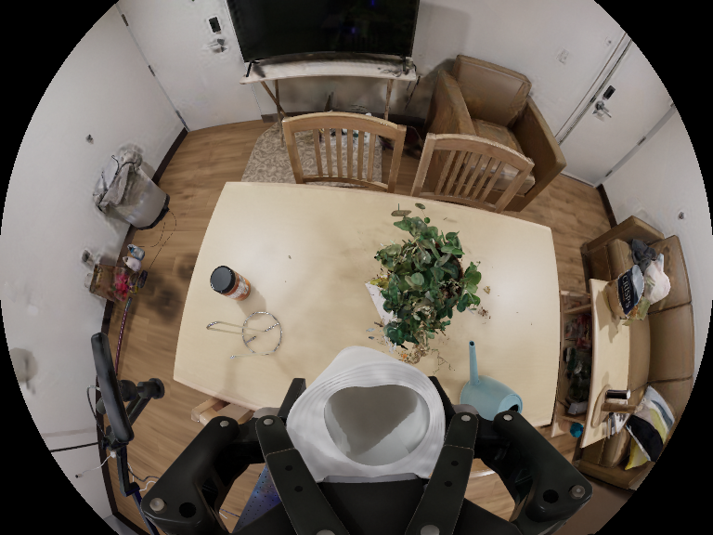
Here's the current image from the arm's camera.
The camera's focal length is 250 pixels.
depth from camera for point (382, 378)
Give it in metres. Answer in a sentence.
The depth of point (382, 378) is 0.093 metres.
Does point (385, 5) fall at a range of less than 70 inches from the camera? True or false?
True
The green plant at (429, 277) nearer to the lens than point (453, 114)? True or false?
True
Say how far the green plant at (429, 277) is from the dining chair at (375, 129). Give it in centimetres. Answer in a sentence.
From the green plant at (429, 277) to the dining chair at (375, 129) it is 60.3 centimetres.
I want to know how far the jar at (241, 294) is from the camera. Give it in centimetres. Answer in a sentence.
Seen from the camera, the jar at (241, 294) lies at a depth of 65.1 centimetres.
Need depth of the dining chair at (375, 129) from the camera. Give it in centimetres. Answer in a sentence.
Seen from the camera, the dining chair at (375, 129) lies at a depth of 80.9 centimetres.
